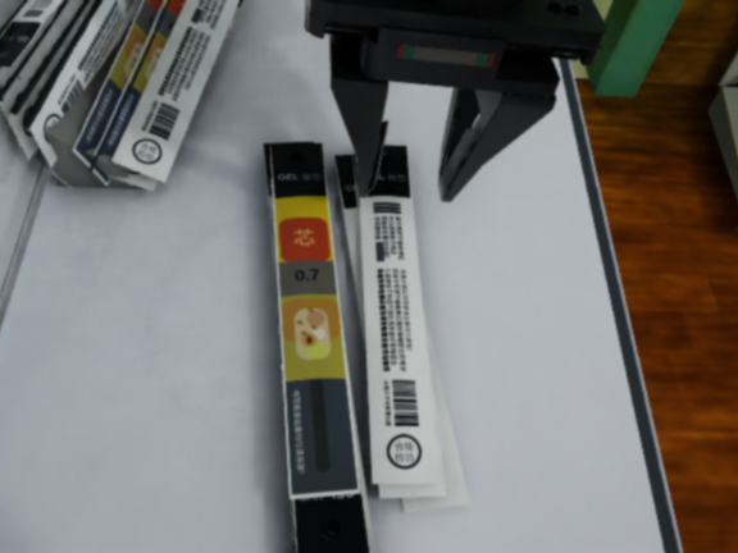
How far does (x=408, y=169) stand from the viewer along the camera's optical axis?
0.375 m

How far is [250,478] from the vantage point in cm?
28.7

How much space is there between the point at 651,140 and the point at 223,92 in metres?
1.834

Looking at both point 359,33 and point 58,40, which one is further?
point 58,40

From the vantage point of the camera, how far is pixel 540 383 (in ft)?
1.060

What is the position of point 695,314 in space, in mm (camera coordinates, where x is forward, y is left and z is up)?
(1697, -741, -86)

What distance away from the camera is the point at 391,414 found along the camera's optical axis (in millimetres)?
298

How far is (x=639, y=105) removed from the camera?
208.7 cm

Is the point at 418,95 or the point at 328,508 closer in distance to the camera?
the point at 328,508

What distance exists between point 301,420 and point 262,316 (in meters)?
0.060

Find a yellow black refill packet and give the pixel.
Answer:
[315, 453]

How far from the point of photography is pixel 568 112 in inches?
16.60

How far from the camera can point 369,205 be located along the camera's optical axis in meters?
0.358

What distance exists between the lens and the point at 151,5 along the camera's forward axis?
38.9 centimetres

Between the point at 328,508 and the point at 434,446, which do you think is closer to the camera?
the point at 328,508

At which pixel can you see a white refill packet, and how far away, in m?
[404, 405], 0.301 m

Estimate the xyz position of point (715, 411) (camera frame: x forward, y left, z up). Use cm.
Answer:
(156.1, -72.3, -28.2)

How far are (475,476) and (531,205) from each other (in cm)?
14.8

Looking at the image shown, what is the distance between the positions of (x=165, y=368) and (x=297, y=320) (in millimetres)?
59
